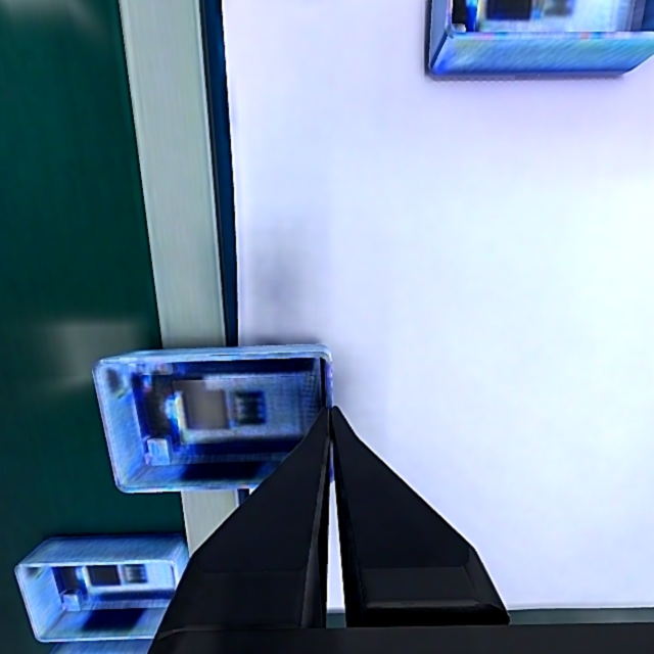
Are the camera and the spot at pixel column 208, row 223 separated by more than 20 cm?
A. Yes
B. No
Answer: B. No
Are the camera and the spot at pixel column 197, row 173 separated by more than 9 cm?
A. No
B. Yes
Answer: B. Yes
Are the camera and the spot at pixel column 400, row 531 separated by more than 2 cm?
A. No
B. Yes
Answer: B. Yes
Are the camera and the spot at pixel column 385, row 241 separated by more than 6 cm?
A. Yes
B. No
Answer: A. Yes
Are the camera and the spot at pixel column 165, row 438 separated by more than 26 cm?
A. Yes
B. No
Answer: B. No
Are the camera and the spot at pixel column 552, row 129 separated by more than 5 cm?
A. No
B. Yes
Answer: B. Yes
